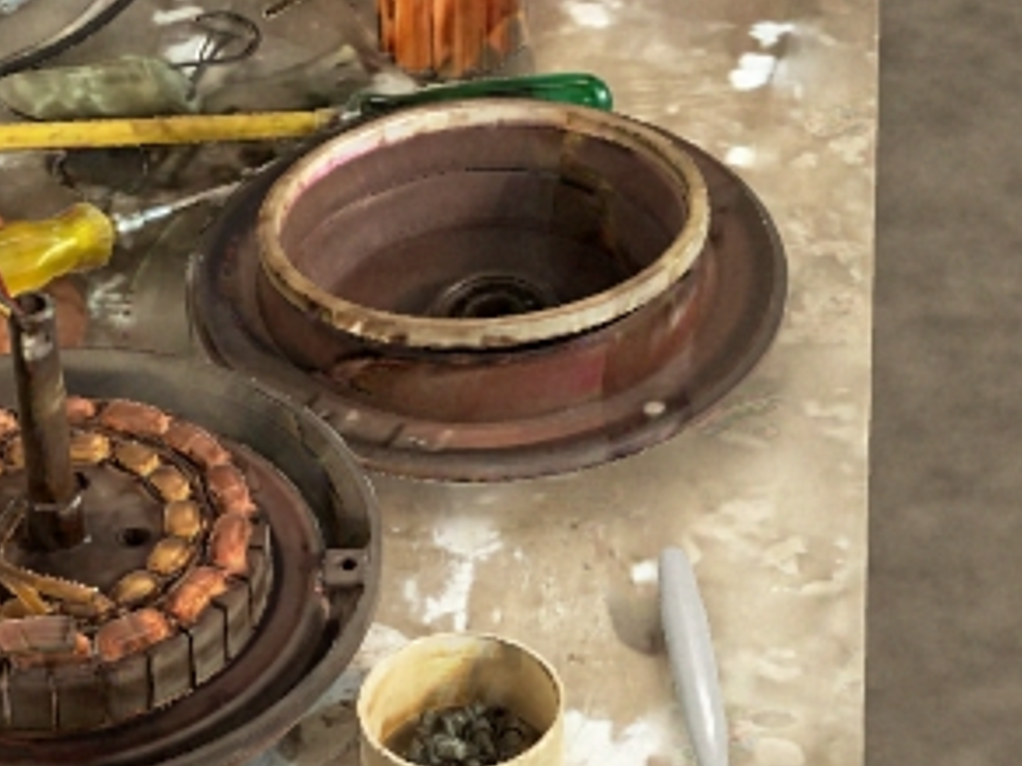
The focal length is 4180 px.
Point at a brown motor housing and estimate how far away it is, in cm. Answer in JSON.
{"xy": [344, 295], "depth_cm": 141.2}
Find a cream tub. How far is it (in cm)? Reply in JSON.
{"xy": [383, 722], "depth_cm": 123.5}
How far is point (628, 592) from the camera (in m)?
1.30
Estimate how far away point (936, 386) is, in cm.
258.3
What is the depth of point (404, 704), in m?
1.24
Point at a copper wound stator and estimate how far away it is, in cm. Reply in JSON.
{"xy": [1, 564], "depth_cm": 120.5}
